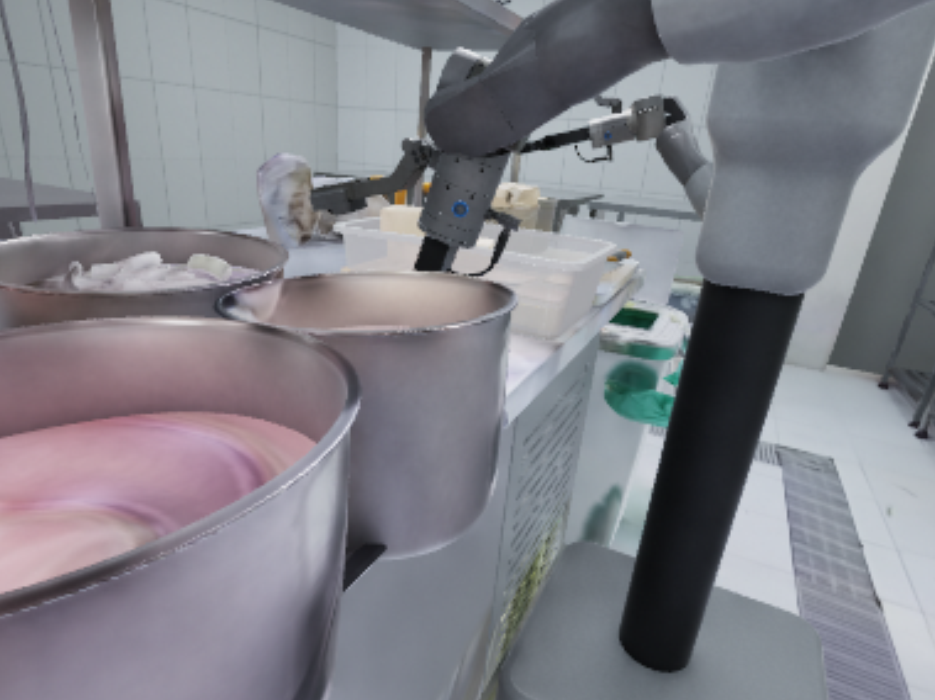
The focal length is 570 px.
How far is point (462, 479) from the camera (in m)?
0.325
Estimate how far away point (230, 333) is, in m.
0.274
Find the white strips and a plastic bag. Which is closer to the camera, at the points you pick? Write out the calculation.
White strips: pixel (127, 269), depth ≈ 43.5 cm
Plastic bag: pixel (297, 227), depth ≈ 121.1 cm
Depths: 43.5 < 121.1
Closer to the camera: white strips
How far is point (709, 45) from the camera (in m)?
0.318
